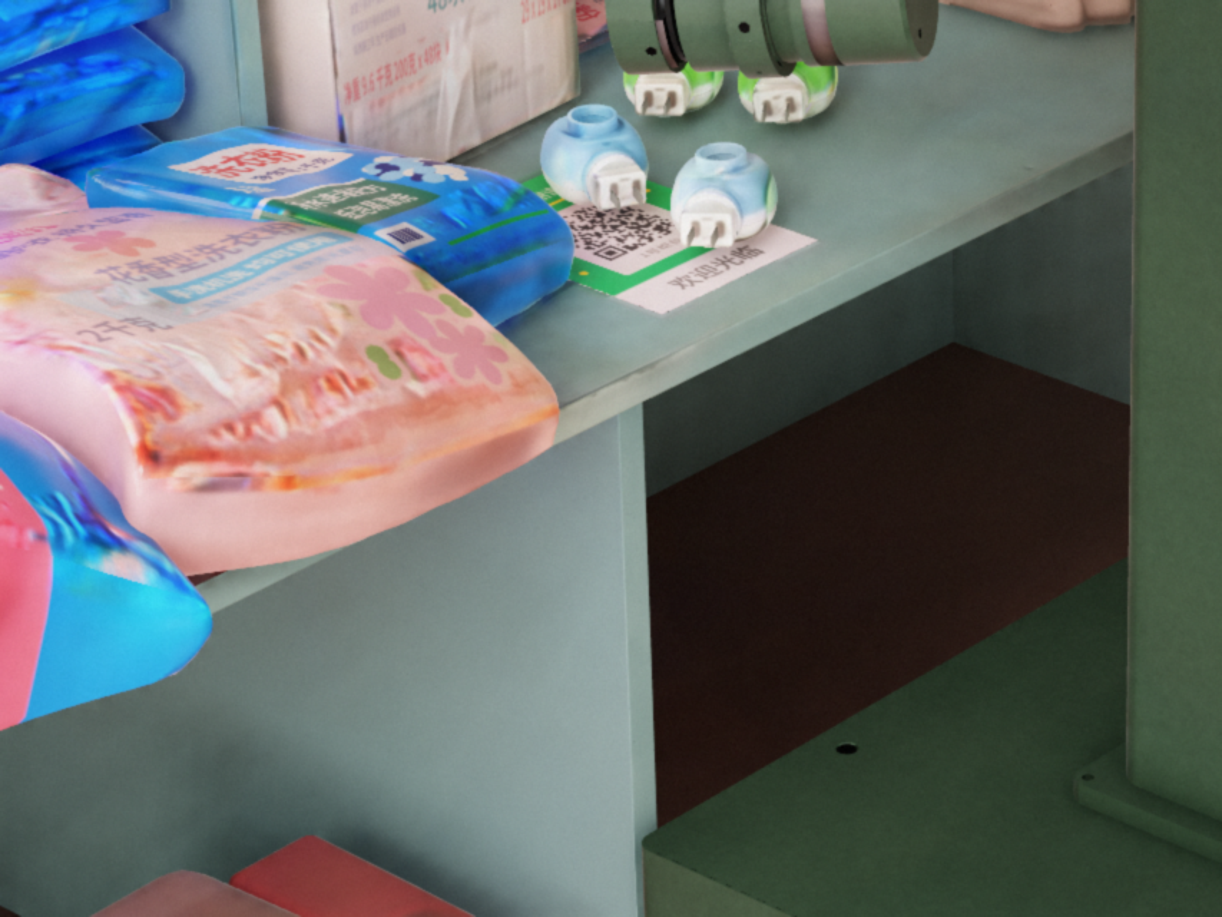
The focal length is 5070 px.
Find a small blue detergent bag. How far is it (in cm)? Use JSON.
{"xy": [499, 260], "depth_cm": 253.9}
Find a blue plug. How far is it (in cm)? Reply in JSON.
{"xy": [734, 195], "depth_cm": 263.3}
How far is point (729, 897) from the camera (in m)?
2.589
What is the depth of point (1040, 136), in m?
2.771
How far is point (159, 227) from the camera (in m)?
2.467
